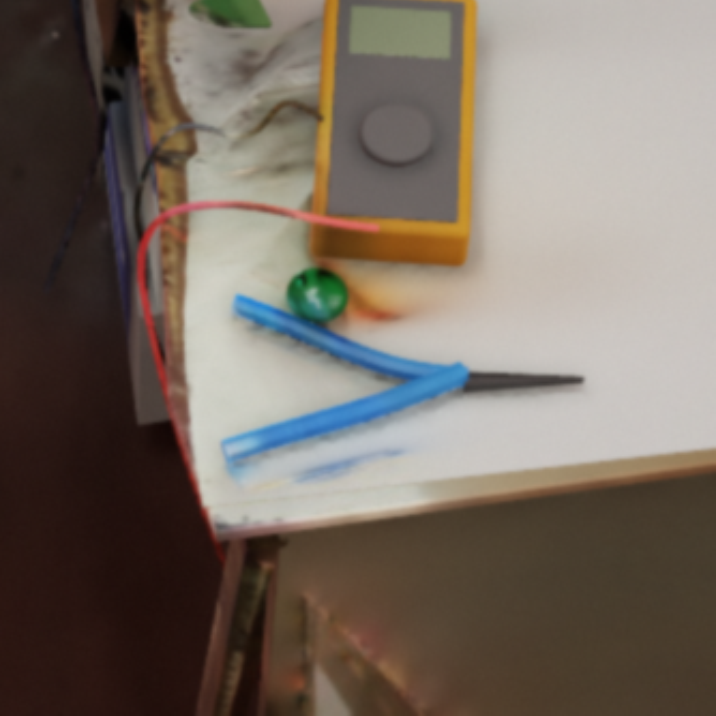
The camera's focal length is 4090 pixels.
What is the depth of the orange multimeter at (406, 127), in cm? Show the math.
Physical span ~ 7.0 cm
Endpoints: (317, 122), (473, 131)
Span in pixels = sqrt((473 - 317)**2 + (131 - 122)**2) = 156 px
Depth = focal length * physical span / span in pixels = 4090 * 7.0 / 156 = 183.5 cm
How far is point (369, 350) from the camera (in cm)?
179.1
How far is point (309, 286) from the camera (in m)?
1.801
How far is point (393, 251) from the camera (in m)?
1.819
